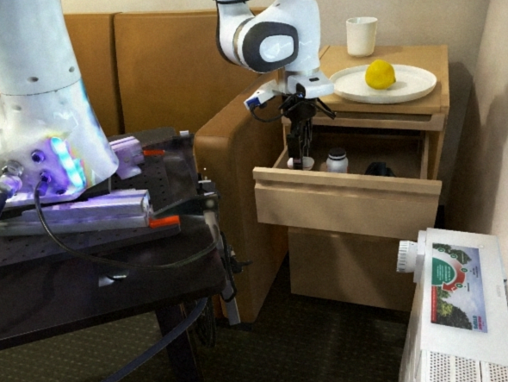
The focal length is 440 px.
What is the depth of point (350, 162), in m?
1.180
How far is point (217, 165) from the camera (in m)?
1.065
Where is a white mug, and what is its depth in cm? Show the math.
Location: (360, 38)
Opposite edges: (346, 37), (375, 37)
Span in pixels = 375 - 346 = 29 px
Actual span: about 8.4 cm
Depth = focal length * actual span / span in pixels = 440 * 8.4 / 29 = 127.4 cm
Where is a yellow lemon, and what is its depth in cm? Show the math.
Location: (382, 78)
Opposite edges: (380, 59), (380, 89)
Span in pixels = 89 - 59 = 30 px
Actual span: about 7.0 cm
Depth = focal length * actual span / span in pixels = 440 * 7.0 / 30 = 102.7 cm
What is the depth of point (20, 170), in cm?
60.7
